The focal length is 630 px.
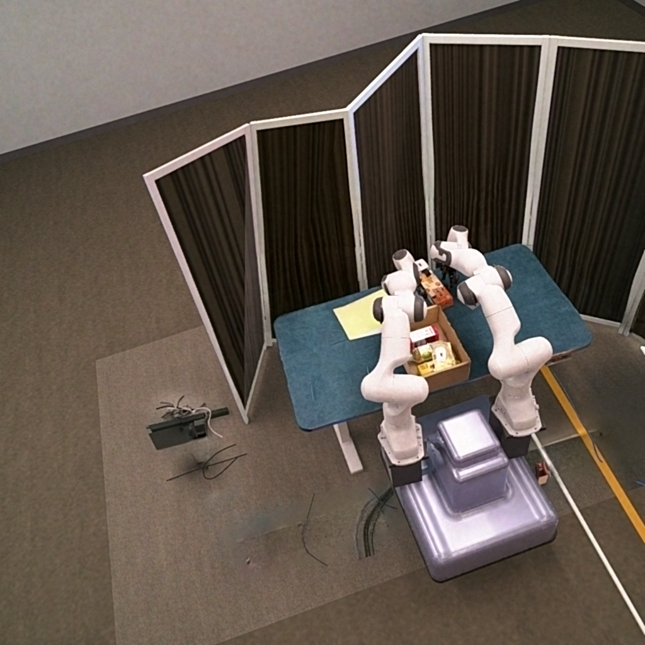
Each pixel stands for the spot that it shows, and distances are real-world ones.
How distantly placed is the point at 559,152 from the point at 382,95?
946 millimetres

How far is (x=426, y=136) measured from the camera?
10.318 ft

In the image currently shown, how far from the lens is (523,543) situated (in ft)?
9.10

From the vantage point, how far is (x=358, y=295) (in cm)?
323.8

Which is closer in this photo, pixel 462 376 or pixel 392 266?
pixel 462 376

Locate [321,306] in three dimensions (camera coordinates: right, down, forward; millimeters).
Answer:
(-5, -83, 3226)

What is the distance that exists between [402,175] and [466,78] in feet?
1.83

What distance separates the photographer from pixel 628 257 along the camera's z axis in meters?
3.31

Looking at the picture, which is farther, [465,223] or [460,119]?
[465,223]

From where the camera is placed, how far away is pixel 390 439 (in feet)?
8.43

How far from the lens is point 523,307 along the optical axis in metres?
3.03

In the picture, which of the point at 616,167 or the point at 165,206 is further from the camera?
the point at 616,167

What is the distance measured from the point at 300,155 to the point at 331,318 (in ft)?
2.77

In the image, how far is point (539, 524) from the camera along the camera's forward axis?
2715 millimetres

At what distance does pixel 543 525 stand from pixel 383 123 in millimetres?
1908

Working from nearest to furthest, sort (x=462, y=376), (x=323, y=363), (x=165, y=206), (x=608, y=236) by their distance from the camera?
(x=165, y=206) < (x=462, y=376) < (x=323, y=363) < (x=608, y=236)

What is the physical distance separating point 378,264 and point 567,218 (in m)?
1.02

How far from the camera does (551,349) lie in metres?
2.40

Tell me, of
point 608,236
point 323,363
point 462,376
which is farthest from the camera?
point 608,236

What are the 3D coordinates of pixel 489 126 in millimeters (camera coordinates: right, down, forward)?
(802, -941, 3010)

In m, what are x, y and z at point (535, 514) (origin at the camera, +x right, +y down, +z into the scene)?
(0.929, 0.839, 2.735)

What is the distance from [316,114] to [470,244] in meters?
1.38

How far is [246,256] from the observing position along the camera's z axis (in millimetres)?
3008
